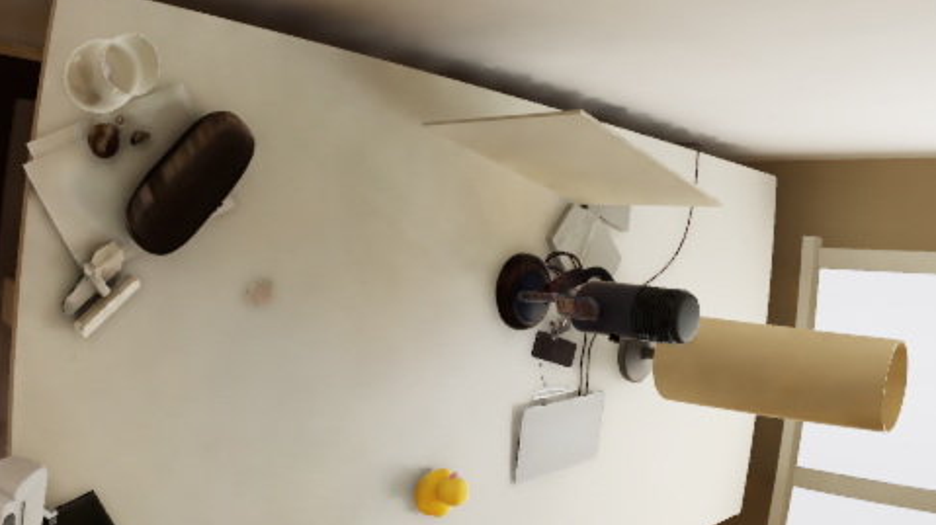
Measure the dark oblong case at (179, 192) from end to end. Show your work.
Real size: about 16.6 cm
Opposite edges: (132, 240), (246, 126)
Size in pixels = sqrt((246 - 132)^2 + (240 - 126)^2) = 161 px
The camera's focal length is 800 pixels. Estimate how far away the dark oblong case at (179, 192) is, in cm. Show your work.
Distance from the camera = focal length * real size / size in pixels = 800 * 16.6 / 161 = 82.5 cm
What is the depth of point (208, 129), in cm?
80.4
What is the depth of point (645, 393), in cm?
137.8
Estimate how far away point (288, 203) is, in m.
0.916
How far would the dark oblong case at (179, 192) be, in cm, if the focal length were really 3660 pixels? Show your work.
Distance from the camera = focal length * real size / size in pixels = 3660 * 16.6 / 161 = 377.4 cm
